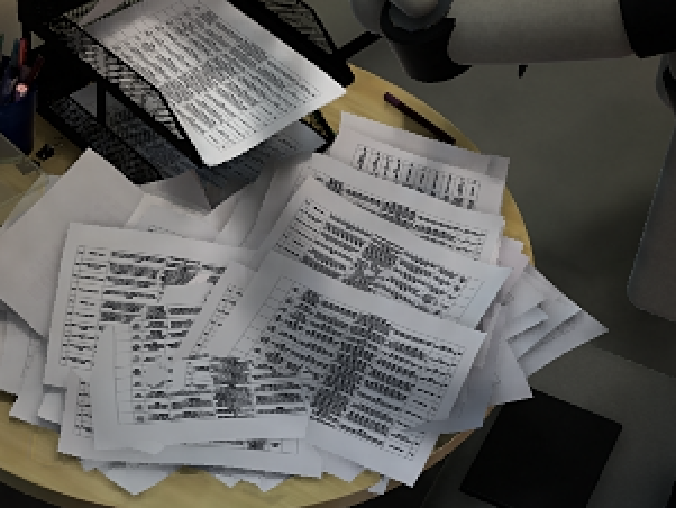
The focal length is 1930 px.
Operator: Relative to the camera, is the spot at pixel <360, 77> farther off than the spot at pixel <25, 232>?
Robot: Yep.
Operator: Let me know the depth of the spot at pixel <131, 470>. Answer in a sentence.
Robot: Measured from the camera, the spot at pixel <131, 470> is 2.03 metres away.
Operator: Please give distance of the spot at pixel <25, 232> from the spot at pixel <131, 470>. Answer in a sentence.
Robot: In the real scene, the spot at pixel <25, 232> and the spot at pixel <131, 470> are separated by 0.32 metres, point to point.
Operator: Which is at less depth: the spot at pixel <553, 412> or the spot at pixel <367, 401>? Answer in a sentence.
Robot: Depth-wise, of the spot at pixel <553, 412> and the spot at pixel <367, 401>, the nearer is the spot at pixel <367, 401>.
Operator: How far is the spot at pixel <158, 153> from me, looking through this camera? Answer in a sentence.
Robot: Judging by eye, the spot at pixel <158, 153> is 2.37 metres from the camera.
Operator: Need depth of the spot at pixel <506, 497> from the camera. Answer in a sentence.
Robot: The spot at pixel <506, 497> is at a depth of 2.36 metres.
